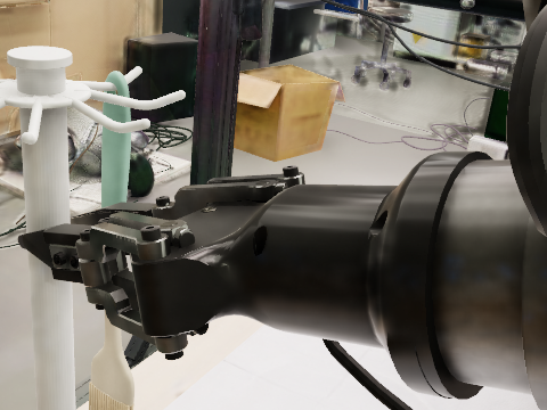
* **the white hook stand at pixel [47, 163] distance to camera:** 29.2 centimeters.
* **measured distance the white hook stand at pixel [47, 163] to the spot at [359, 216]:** 14.9 centimeters.
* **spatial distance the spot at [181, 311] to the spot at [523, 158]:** 13.8 centimeters.
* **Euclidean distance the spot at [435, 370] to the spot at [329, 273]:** 3.9 centimeters.
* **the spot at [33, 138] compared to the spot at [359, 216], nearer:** The spot at [359, 216].
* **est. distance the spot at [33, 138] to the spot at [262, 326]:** 70.0 centimeters.
